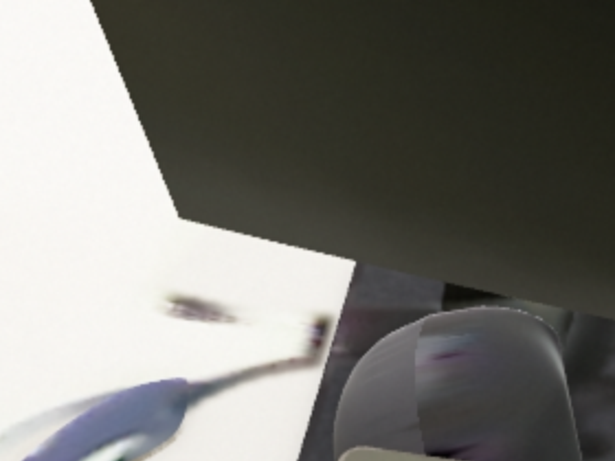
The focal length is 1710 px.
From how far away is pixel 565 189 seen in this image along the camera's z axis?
32.0 cm

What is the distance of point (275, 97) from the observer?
0.351 m

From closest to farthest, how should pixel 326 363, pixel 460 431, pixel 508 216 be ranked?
pixel 508 216
pixel 460 431
pixel 326 363

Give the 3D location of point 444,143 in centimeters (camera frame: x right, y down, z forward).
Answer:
(2.6, -1.7, 32.9)

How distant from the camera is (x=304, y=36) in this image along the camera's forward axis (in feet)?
1.054

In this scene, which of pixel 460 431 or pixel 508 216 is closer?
pixel 508 216

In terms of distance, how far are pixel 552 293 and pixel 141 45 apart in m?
0.108

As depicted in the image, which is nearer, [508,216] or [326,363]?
[508,216]

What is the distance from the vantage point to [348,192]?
378 millimetres

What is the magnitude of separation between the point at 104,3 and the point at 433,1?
9.7 centimetres

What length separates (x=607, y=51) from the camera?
0.269m

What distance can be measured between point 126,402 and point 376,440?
0.090 metres

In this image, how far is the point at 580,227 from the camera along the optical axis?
33.1cm

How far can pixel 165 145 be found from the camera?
0.403 meters

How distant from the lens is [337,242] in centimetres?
41.1

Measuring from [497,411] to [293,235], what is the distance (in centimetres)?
9.1

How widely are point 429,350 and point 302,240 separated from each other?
0.294ft

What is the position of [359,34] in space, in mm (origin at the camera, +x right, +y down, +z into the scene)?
(9, -35, 309)

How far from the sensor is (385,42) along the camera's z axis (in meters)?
0.306

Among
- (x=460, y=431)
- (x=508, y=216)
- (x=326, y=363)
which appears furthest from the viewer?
(x=326, y=363)

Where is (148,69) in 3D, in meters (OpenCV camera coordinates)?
(-0.035, -0.035, 0.372)

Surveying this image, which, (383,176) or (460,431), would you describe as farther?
(460,431)

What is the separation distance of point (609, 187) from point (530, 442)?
170 millimetres
